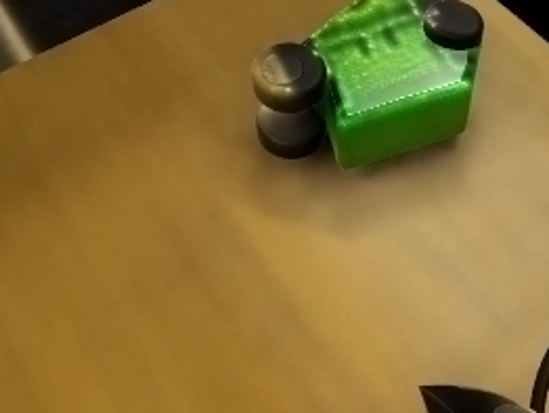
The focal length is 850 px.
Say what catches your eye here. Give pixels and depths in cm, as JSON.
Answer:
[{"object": "green toy car", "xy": [430, 49], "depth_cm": 24.9}]

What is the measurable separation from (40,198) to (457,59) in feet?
0.443

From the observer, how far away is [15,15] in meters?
1.425

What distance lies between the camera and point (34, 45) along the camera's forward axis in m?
1.378

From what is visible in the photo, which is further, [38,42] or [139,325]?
[38,42]

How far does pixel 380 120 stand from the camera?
0.787 feet

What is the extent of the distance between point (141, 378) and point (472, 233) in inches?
3.95

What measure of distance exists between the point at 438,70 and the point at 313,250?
6.4 centimetres

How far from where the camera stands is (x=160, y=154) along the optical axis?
27.5cm

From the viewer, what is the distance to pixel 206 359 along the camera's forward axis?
23.2 cm

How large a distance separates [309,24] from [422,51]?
2.48 inches

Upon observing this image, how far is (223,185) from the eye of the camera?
265mm

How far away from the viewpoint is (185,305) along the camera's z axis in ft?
0.795

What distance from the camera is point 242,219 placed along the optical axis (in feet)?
0.842

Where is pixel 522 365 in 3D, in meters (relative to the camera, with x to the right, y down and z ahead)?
(0.064, 0.041, 0.220)

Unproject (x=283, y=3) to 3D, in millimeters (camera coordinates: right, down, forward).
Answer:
(3, -74, 308)
